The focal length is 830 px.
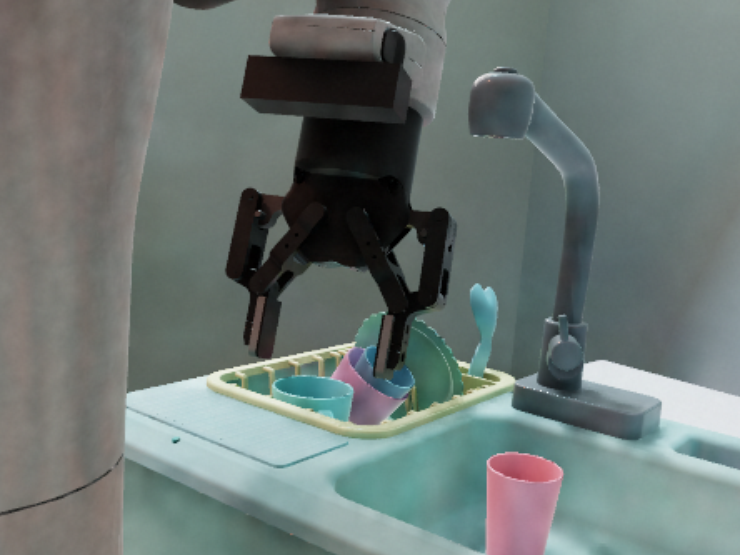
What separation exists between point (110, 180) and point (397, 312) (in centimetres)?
26.6

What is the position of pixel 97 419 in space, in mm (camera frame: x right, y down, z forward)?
(-85, 44, 262)

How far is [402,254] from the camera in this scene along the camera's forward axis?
160.8 centimetres

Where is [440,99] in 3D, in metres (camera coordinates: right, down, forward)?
(0.138, -0.345, 1.606)

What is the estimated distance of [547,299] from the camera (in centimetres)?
180.5

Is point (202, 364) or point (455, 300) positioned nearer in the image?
point (202, 364)

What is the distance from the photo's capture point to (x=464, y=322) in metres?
1.76

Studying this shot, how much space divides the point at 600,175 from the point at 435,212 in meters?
1.29

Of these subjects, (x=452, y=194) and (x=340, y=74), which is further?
(x=452, y=194)

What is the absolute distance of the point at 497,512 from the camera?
1.439 ft

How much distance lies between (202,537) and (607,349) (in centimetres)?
139.6

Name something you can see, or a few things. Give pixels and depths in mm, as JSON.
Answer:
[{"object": "yellow dish rack", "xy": [475, 385], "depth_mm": 566}, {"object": "pink cup", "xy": [520, 545], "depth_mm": 436}, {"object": "teal spoon", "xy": [487, 314], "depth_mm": 579}]

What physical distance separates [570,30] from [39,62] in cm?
167.6

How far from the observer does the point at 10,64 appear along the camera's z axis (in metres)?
0.20

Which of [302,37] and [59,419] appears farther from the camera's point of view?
[302,37]

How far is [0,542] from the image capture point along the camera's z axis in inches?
9.45

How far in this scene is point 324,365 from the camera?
1.942ft

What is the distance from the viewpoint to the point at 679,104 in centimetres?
155.4
